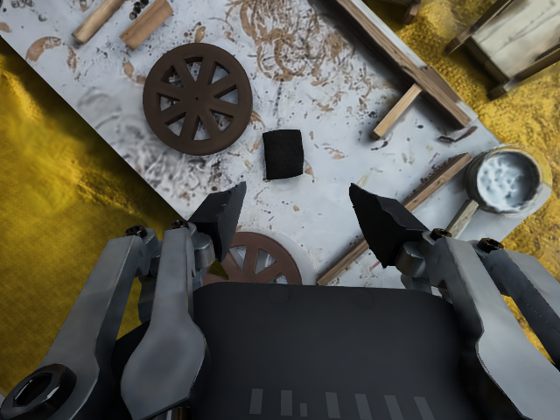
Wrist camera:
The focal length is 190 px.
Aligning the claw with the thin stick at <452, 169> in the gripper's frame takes 180 mm to the right and 17 mm down.
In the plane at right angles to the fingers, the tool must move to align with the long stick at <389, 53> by 108 mm to the right and 96 mm up.
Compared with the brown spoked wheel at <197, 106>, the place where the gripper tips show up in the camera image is lower.
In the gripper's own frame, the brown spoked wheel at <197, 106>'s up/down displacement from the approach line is 44 mm up.
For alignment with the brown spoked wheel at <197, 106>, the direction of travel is left.
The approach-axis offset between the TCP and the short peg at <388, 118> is 118 mm.
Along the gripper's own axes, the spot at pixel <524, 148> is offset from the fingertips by 251 mm to the right, 5 mm up and 97 mm forward.
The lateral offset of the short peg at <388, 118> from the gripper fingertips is 107 mm to the right.
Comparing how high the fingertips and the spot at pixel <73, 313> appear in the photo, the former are higher.
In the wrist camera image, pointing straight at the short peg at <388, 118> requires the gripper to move up.
